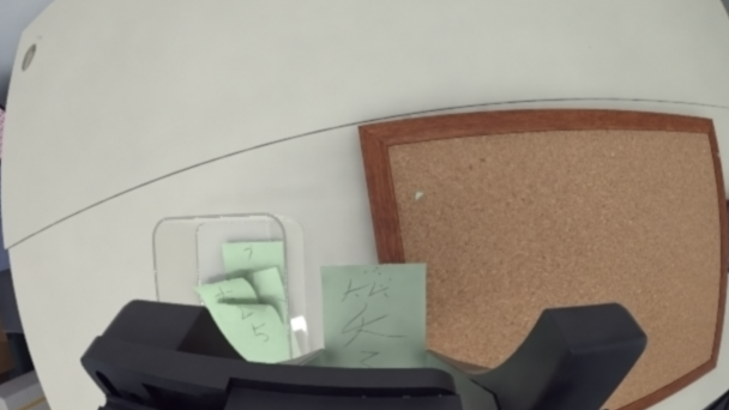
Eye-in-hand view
Could you tell me how far to the left or right the clear box @ x=175, y=255 is from the fingers? A rough figure will do. Answer: 0.15 metres to the left.
camera to the clear box @ x=175, y=255 distance pls
A rough figure will do. Answer: 0.21 metres.
